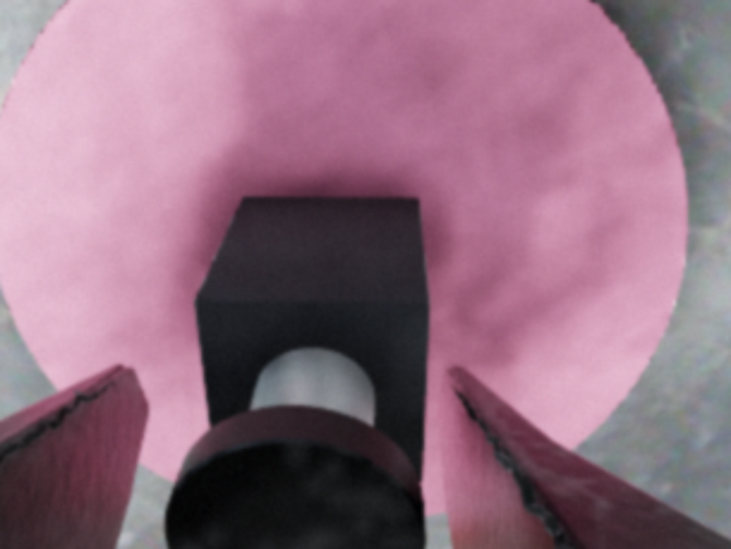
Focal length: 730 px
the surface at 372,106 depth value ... 10 cm
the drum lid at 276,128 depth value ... 10 cm
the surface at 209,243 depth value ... 11 cm
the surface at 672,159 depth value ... 10 cm
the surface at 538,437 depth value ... 7 cm
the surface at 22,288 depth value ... 11 cm
